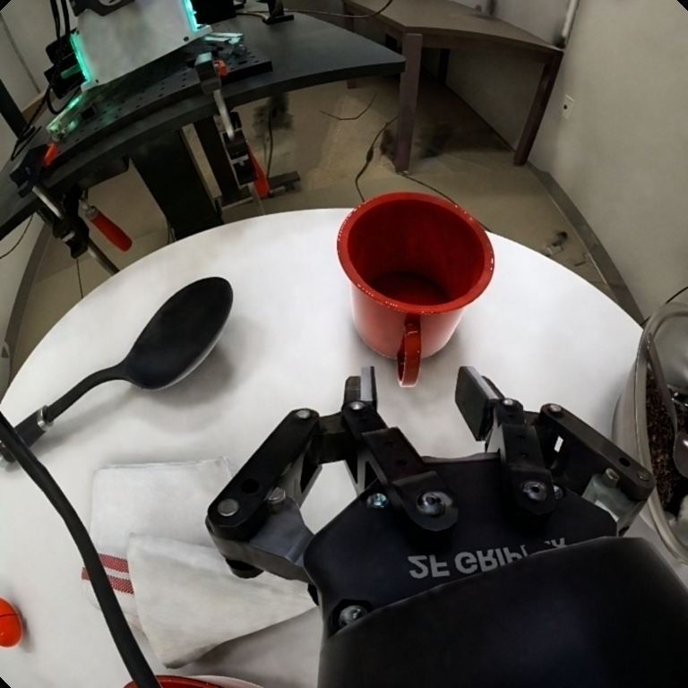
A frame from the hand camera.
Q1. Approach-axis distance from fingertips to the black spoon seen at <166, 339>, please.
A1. Approximately 3.0 inches.

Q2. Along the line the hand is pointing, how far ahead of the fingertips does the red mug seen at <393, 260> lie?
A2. Approximately 4.2 inches.

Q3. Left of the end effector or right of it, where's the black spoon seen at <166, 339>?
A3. Left.

